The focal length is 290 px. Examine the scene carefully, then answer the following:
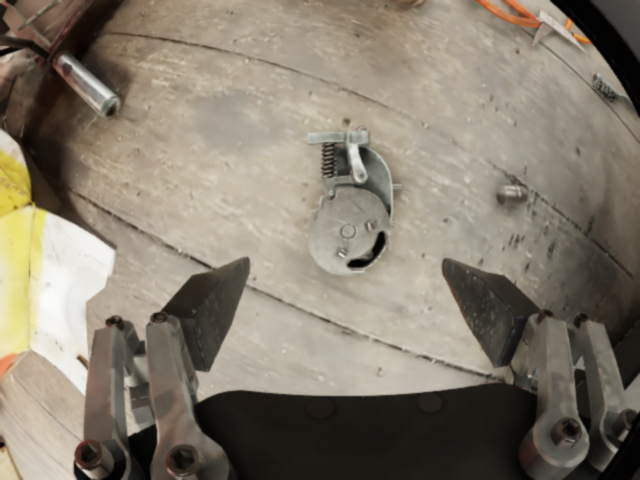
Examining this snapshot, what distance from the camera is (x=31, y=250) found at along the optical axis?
20.1 centimetres

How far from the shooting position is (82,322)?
0.778ft

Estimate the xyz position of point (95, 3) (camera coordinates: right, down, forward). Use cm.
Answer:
(-26.6, -28.0, 18.1)

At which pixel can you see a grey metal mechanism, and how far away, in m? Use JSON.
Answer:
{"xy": [342, 239], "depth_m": 0.188}

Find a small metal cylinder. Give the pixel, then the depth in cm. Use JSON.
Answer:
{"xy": [512, 194], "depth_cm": 20.2}

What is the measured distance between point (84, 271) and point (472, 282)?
0.34 metres

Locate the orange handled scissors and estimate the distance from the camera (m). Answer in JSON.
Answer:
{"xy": [554, 23], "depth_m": 0.189}

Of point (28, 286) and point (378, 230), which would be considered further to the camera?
point (28, 286)

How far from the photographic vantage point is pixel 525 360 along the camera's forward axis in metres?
0.06

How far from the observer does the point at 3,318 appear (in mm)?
161

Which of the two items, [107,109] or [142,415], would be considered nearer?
[142,415]

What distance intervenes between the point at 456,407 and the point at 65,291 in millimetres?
371

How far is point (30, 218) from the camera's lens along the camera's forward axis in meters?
0.18

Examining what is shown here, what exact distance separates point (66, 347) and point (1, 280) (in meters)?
0.13

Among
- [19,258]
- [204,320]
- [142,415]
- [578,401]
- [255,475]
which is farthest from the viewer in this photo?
[19,258]

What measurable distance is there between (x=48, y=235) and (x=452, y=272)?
0.35 m

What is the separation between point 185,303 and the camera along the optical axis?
77mm

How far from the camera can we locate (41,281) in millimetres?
226

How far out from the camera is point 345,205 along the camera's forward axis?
0.18m

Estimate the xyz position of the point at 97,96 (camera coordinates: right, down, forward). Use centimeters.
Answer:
(-21.3, -13.7, 19.3)
